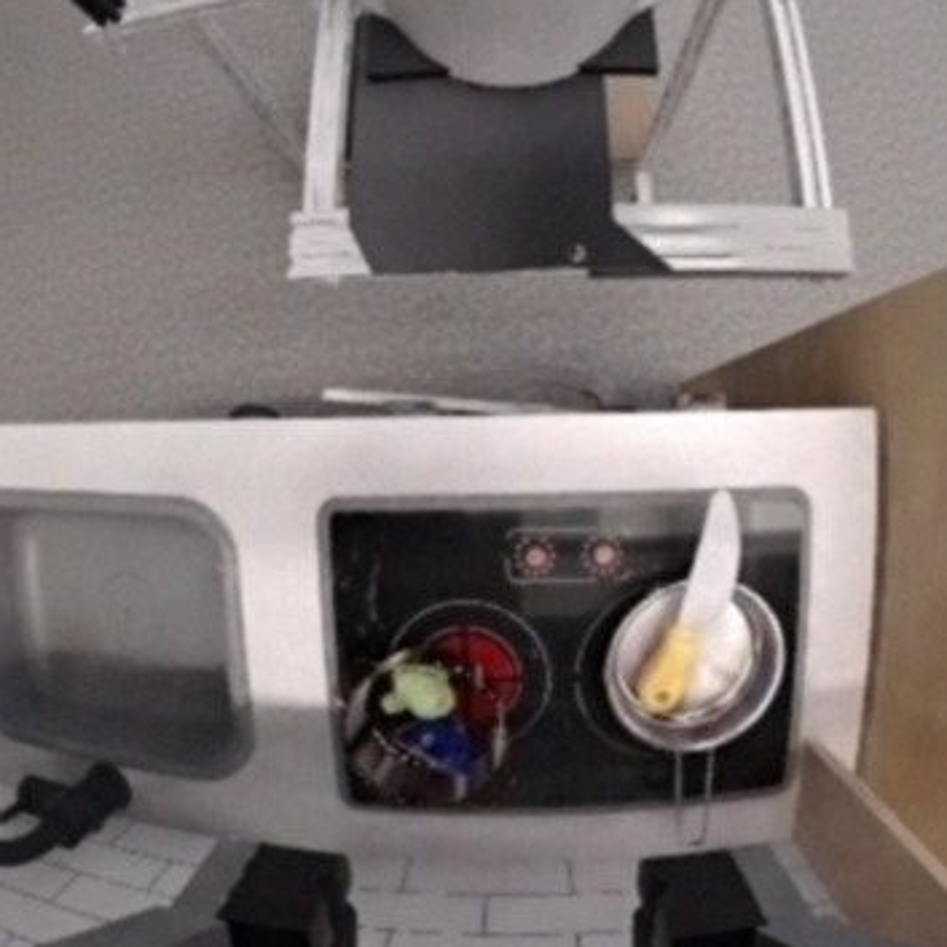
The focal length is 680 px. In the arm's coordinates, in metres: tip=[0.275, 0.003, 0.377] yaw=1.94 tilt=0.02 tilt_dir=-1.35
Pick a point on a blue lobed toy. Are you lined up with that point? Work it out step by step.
Blue lobed toy: pixel (433, 741)
Going straight down, the gripper lands at: (519, 539)
Offset right in the picture ≈ -0.044 m
Offset up in the picture ≈ -0.103 m
Picture right, in the arm's axes = (cos(yaw), sin(yaw)) = (cos(1.94), sin(1.94)) = (-0.361, 0.933)
Picture up, in the arm's axes = (-sin(yaw), cos(yaw)) = (-0.933, -0.361)
Move = offset right * picture right + offset up * picture up = -0.044 * (-0.361, 0.933) + (-0.103) * (-0.933, -0.361) = (0.112, -0.004) m
Target = tip + move = (0.275, 0.003) + (0.112, -0.004) = (0.387, -0.001) m
Distance to move = sqrt(0.112^2 + (-0.004)^2) = 0.112 m
Lined up (within 0.02 m)? 0.112 >= 0.02, so no
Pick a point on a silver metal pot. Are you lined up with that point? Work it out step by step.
Silver metal pot: pixel (714, 704)
Going straight down, the gripper lands at: (519, 539)
Offset right in the picture ≈ 0.112 m
Offset up in the picture ≈ -0.098 m
Picture right, in the arm's axes = (cos(yaw), sin(yaw)) = (cos(1.94), sin(1.94)) = (-0.361, 0.933)
Picture up, in the arm's axes = (-sin(yaw), cos(yaw)) = (-0.933, -0.361)
Move = offset right * picture right + offset up * picture up = 0.112 * (-0.361, 0.933) + (-0.098) * (-0.933, -0.361) = (0.051, 0.140) m
Target = tip + move = (0.275, 0.003) + (0.051, 0.140) = (0.326, 0.143) m
Distance to move = sqrt(0.051^2 + 0.140^2) = 0.149 m
Lined up (within 0.02 m)? 0.149 >= 0.02, so no
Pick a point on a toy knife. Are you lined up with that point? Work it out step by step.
Toy knife: pixel (672, 672)
Going straight down, the gripper lands at: (519, 539)
Offset right in the picture ≈ 0.081 m
Offset up in the picture ≈ -0.069 m
Picture right, in the arm's axes = (cos(yaw), sin(yaw)) = (cos(1.94), sin(1.94)) = (-0.361, 0.933)
Picture up, in the arm's axes = (-sin(yaw), cos(yaw)) = (-0.933, -0.361)
Move = offset right * picture right + offset up * picture up = 0.081 * (-0.361, 0.933) + (-0.069) * (-0.933, -0.361) = (0.035, 0.100) m
Target = tip + move = (0.275, 0.003) + (0.035, 0.100) = (0.310, 0.103) m
Distance to move = sqrt(0.035^2 + 0.100^2) = 0.106 m
Lined up (within 0.02 m)? 0.106 >= 0.02, so no
